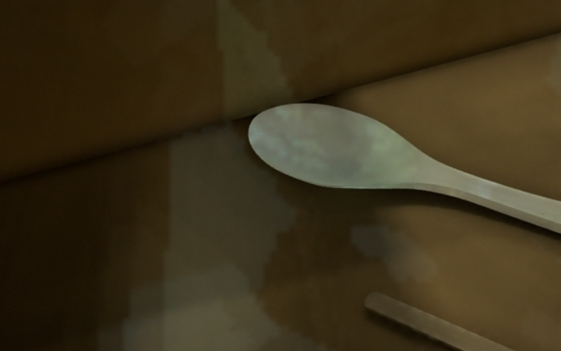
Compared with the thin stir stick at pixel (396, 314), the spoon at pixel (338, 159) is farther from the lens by 5 cm.
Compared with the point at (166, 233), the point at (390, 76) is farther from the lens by 3 cm.
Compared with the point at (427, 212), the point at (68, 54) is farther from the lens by 4 cm.
